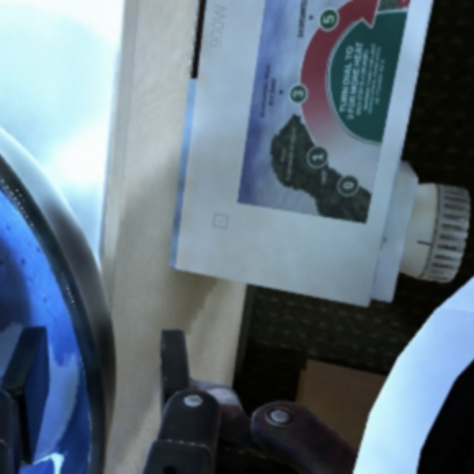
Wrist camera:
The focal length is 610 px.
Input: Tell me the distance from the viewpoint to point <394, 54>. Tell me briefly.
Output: The camera is 33.0 centimeters from point <394, 54>.
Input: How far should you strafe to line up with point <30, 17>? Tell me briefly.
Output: It comes to 2.8 centimeters left.
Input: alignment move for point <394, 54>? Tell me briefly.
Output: Shift it 14.4 centimeters right and 8.6 centimeters up.
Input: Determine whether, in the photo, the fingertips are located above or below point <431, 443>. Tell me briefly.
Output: In the photo, the fingertips are above point <431, 443>.
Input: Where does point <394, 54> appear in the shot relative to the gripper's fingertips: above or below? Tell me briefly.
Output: In the shot, point <394, 54> is above the gripper's fingertips.
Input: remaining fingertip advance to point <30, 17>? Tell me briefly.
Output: Close to 5.4 centimeters.
